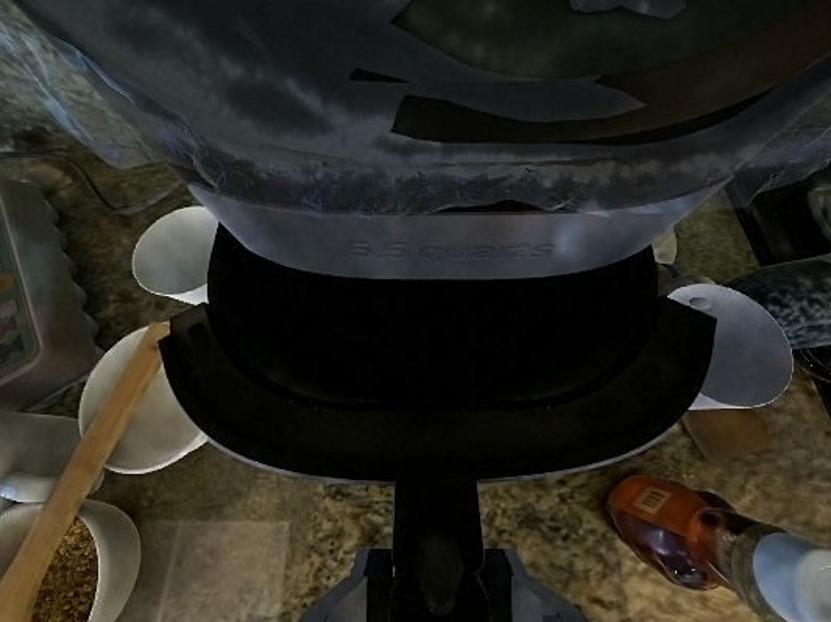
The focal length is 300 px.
axial distance tip to the wooden spatula near (22,571): 93 millimetres.
the honey bottle near (694,535) approach depth from the fingertips: 68 millimetres.
the honey bottle near (694,535) side relative to gripper (left/right): Right.
alignment offset from the gripper's centerline to the wooden spatula near (22,571): 287 millimetres left, 69 millimetres down.
